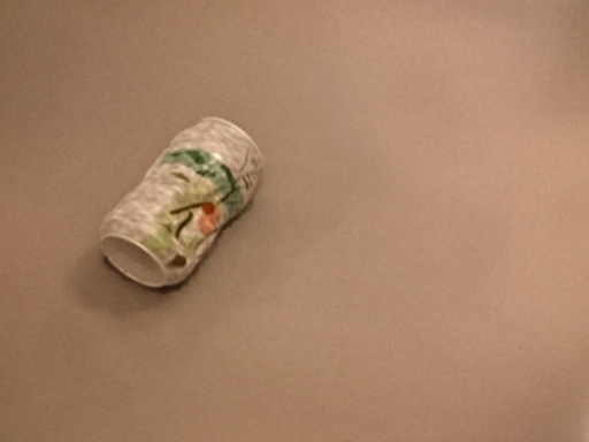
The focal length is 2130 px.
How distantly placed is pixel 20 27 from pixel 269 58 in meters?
0.181

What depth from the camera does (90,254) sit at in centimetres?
140.7

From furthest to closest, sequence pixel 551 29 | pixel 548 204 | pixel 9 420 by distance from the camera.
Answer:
pixel 551 29, pixel 548 204, pixel 9 420

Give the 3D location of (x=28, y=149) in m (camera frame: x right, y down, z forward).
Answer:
(-0.182, -0.049, 1.460)

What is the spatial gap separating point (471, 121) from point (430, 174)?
56 mm

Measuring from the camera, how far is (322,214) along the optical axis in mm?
1431

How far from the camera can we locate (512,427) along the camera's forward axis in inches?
52.44

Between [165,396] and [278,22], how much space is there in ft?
1.071

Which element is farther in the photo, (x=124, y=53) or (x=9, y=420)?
(x=124, y=53)

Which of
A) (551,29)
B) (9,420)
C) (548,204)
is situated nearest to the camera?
(9,420)

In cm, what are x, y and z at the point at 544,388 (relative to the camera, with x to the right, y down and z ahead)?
(15.8, 10.6, 135.0)

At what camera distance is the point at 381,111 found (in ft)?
4.877

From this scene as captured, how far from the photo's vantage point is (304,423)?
1331 mm

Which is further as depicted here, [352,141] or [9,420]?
[352,141]

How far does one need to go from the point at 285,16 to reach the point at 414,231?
0.693 feet

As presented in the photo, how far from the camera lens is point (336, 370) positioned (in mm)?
1356

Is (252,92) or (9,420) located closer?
(9,420)

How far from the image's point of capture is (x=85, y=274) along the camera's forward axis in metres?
1.397

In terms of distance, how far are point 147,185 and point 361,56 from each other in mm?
225

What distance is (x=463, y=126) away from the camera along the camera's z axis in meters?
1.480

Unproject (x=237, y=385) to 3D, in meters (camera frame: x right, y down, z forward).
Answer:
(-0.036, 0.104, 1.347)

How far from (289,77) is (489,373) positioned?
278 millimetres

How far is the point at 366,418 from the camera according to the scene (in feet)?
4.377
